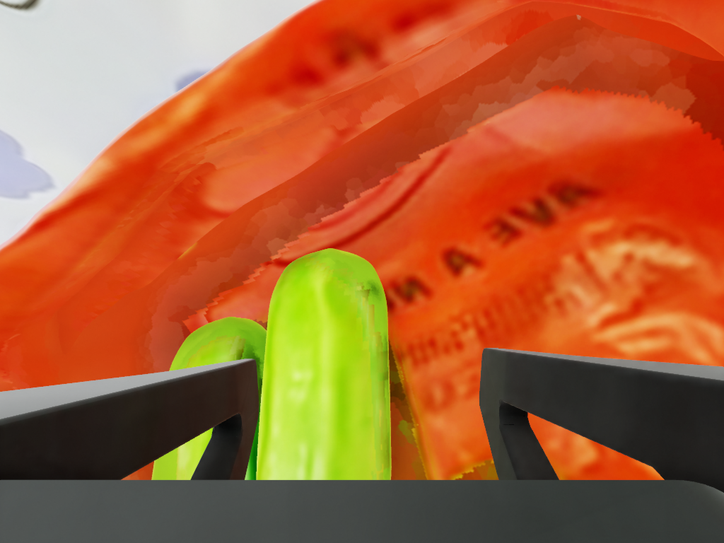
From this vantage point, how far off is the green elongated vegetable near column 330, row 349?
14.6 centimeters
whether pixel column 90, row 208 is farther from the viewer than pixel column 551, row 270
no
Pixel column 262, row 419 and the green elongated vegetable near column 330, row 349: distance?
3.2 centimeters
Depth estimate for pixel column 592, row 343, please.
14.6 centimeters
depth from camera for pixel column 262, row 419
14.7 centimeters
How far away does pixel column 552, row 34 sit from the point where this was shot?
16.0 centimeters
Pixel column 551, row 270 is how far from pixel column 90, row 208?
14.5 centimeters
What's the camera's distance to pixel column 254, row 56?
10.5 centimeters
